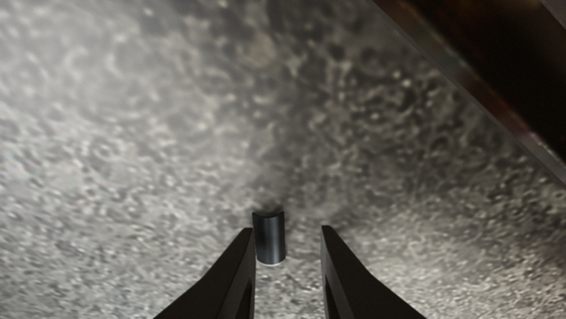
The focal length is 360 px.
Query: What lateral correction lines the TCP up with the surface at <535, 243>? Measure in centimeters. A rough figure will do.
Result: 9 cm right.
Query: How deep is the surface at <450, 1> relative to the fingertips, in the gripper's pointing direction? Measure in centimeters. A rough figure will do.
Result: About 3 cm.
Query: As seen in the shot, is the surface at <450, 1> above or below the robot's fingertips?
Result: Above.
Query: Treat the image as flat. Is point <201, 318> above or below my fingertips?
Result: Below.
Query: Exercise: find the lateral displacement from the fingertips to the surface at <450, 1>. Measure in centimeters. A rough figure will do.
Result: 5 cm right.
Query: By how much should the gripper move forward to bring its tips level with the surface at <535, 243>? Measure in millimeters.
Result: About 8 mm.
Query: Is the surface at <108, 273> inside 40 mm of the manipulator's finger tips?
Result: No.
